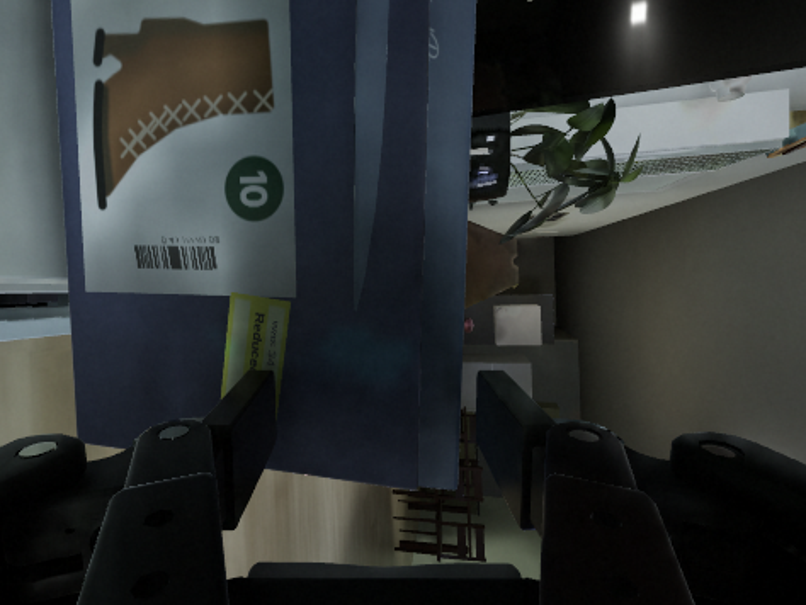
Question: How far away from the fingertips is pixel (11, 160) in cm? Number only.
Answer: 13.1

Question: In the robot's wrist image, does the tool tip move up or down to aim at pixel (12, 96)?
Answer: up

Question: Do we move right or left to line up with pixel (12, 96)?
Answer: left

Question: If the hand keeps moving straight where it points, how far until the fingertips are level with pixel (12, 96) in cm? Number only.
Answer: 1.7

